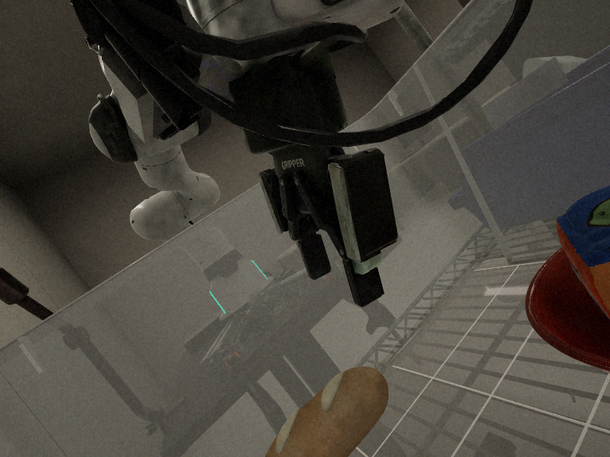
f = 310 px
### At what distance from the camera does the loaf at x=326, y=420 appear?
0.255 m

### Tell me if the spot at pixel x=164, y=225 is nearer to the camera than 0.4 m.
No

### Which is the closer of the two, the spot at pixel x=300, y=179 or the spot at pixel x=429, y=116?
The spot at pixel x=429, y=116

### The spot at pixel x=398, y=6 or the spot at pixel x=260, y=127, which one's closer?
The spot at pixel x=260, y=127

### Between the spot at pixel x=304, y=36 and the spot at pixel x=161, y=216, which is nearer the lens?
The spot at pixel x=304, y=36

